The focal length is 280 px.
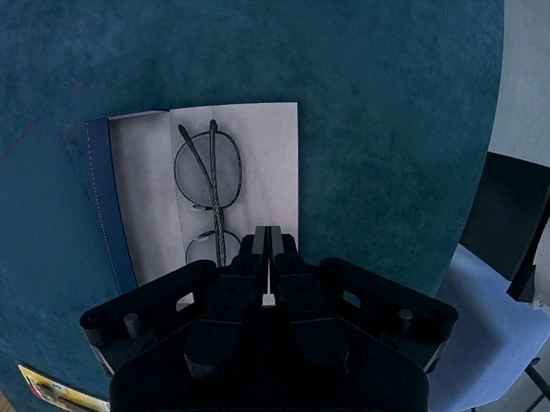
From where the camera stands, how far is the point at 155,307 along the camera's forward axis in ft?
0.276

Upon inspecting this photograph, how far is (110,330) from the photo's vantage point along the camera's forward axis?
2.77 inches

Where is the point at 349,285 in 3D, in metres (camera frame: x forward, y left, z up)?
(0.096, -0.027, -0.029)

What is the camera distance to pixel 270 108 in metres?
0.167

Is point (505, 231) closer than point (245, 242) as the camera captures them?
No

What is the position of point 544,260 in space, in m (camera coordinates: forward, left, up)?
(0.194, -0.291, -0.058)

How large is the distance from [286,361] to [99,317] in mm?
59

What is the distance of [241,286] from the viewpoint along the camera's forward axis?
0.086 m

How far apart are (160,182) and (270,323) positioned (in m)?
0.138

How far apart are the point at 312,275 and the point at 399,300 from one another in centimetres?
3.1

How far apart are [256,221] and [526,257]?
307 millimetres

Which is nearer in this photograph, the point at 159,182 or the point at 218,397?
the point at 218,397

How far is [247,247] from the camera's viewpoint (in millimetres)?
136

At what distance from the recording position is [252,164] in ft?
0.584

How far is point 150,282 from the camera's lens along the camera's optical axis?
94mm

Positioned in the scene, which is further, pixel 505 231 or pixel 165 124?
pixel 505 231

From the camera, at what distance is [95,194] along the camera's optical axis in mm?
152
